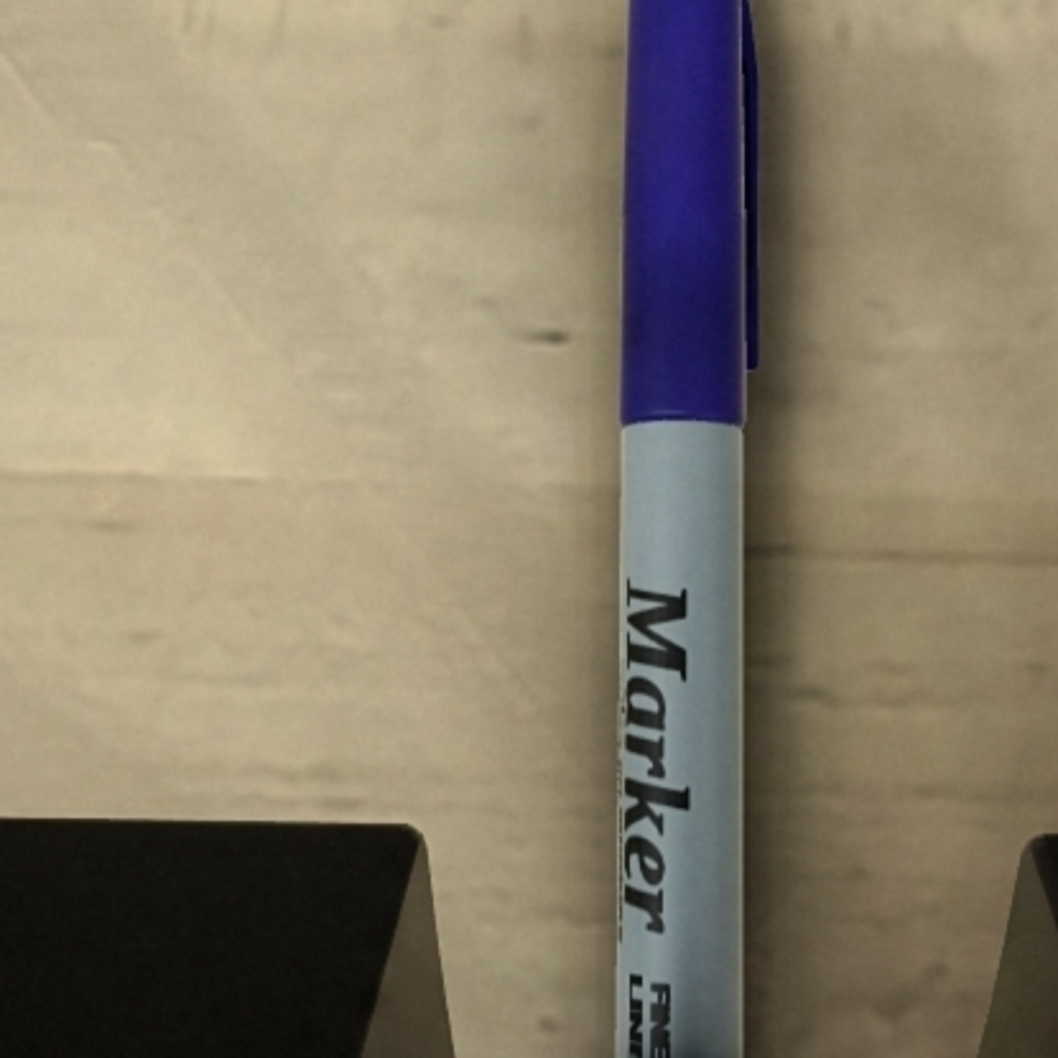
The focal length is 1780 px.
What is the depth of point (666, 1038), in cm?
14.9
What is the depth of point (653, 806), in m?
0.153
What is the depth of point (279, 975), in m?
0.046
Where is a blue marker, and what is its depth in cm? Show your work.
Location: (659, 766)
Opposite edges: (619, 773), (741, 773)
Size in pixels = 741 - 619 = 122 px
Real size: about 1.1 cm
Depth = focal length * real size / size in pixels = 1780 * 1.1 / 122 = 16.0 cm
